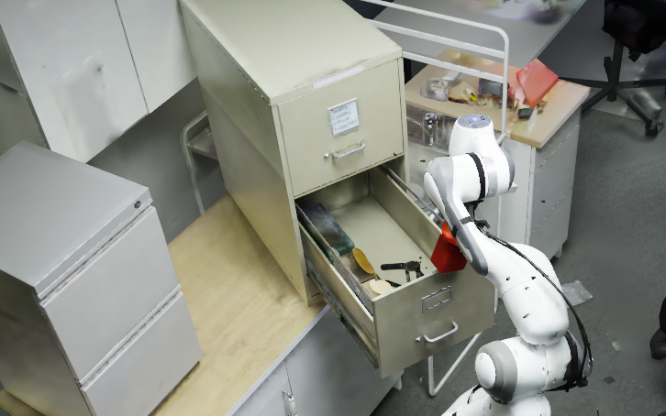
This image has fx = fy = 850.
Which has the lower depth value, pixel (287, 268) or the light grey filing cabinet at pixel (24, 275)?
light grey filing cabinet at pixel (24, 275)
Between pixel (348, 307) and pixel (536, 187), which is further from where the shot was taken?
pixel (536, 187)
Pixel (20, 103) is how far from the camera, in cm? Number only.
235
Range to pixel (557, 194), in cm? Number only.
354
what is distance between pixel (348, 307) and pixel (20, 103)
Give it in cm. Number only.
108
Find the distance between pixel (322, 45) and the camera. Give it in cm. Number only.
229
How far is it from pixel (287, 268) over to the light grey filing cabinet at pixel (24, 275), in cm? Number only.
99
